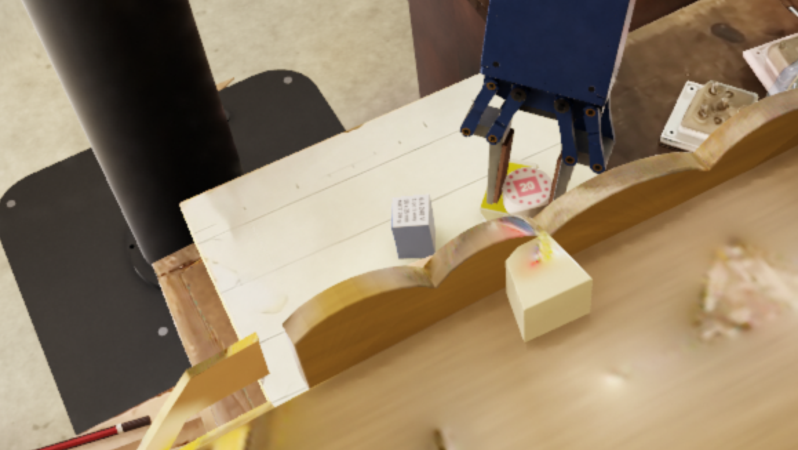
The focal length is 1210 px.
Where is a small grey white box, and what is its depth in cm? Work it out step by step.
Location: (415, 216)
Edge pixels: (391, 229), (434, 224)
Size in pixels = √((434 − 391)² + (229 − 224)²) = 43 px
True size ≈ 3.2 cm
Distance = focal length × true size / size in pixels = 1210 × 3.2 / 43 = 90.0 cm
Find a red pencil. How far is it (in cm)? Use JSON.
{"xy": [76, 441], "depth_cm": 95.8}
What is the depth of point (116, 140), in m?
1.320
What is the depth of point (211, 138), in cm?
138.0
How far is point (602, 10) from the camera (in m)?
0.705
